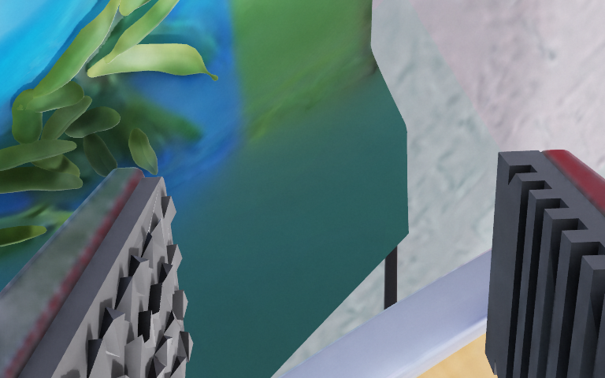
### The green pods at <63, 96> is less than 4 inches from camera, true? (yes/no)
No.

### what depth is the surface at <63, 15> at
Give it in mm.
It's roughly 211 millimetres from the lens.

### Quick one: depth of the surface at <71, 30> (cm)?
22 centimetres, roughly.

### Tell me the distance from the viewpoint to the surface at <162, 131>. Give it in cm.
It's 25 centimetres away.

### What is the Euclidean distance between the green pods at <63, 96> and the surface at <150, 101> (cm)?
Looks like 3 centimetres.

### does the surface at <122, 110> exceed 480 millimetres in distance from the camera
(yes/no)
No.

